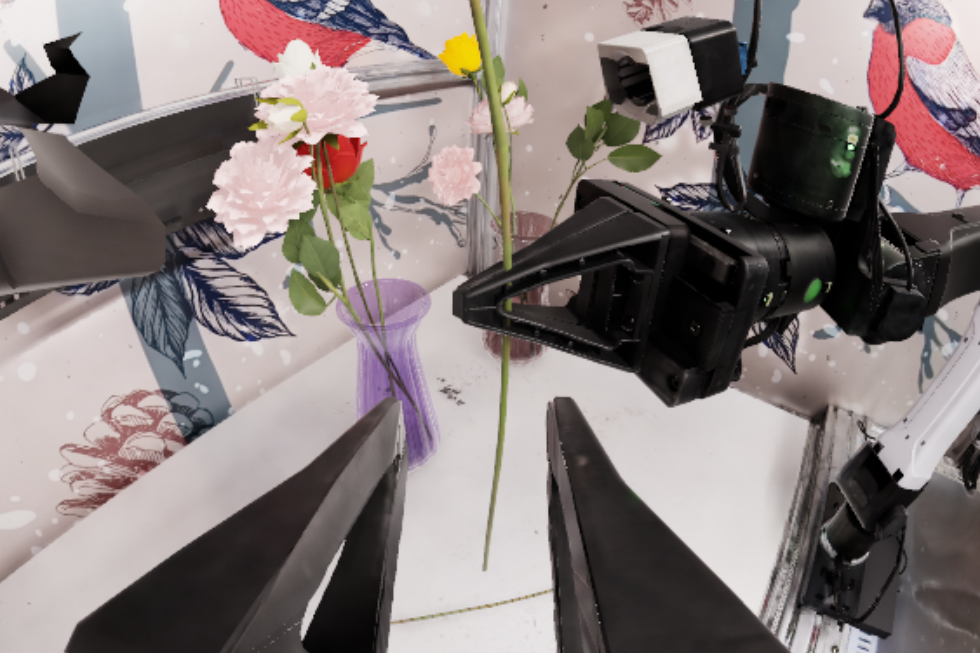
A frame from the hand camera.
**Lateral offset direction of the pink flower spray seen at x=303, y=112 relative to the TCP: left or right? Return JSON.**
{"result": "left"}

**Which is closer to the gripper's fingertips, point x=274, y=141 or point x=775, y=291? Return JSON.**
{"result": "point x=775, y=291"}

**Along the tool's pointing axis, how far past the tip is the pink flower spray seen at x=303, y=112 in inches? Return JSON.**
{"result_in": 8.2}

